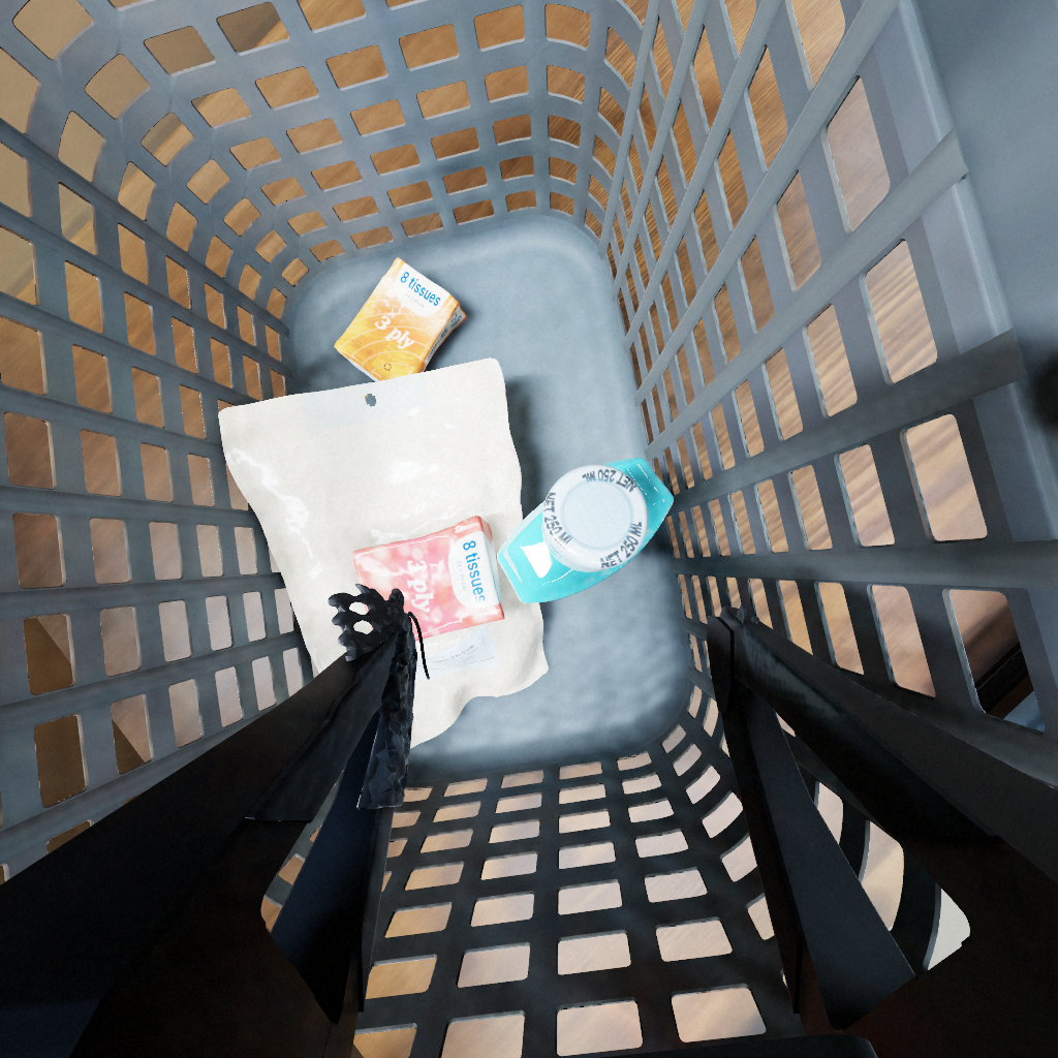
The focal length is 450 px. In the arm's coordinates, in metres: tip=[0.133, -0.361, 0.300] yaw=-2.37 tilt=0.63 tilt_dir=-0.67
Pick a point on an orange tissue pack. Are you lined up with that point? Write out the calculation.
Orange tissue pack: at (410, 312)
Going straight down, the gripper lands at: (566, 584)
Gap right in the picture ≈ -0.104 m
Gap up in the picture ≈ 0.183 m
Picture right, in the arm's axes = (cos(yaw), sin(yaw)) = (cos(-2.37), sin(-2.37)) = (-0.717, -0.697)
Picture up, in the arm's axes = (-sin(yaw), cos(yaw)) = (0.697, -0.717)
Move = gap right · picture right + gap up · picture up = -0.104 · (-0.717, -0.697) + 0.183 · (0.697, -0.717) = (0.202, -0.059) m
Goal = tip + move = (0.133, -0.361) + (0.202, -0.059) = (0.335, -0.420) m
Length of the move = √(0.202² + (-0.059)²) = 0.210 m
Lined up (within 0.02 m)? 0.210 ≥ 0.02, so no
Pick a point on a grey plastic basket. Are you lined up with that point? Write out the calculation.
Grey plastic basket: at (947, 88)
Going straight down, the gripper lands at: (566, 584)
Gap right in the picture ≈ 0.067 m
Gap up in the picture ≈ 0.098 m
Picture right, in the arm's axes = (cos(yaw), sin(yaw)) = (cos(-2.37), sin(-2.37)) = (-0.717, -0.697)
Picture up, in the arm's axes = (-sin(yaw), cos(yaw)) = (0.697, -0.717)
Move = gap right · picture right + gap up · picture up = 0.067 · (-0.717, -0.697) + 0.098 · (0.697, -0.717) = (0.020, -0.117) m
Goal = tip + move = (0.133, -0.361) + (0.020, -0.117) = (0.153, -0.478) m
Length of the move = √(0.020² + (-0.117)²) = 0.119 m
Lined up (within 0.02 m)? 0.119 ≥ 0.02, so no
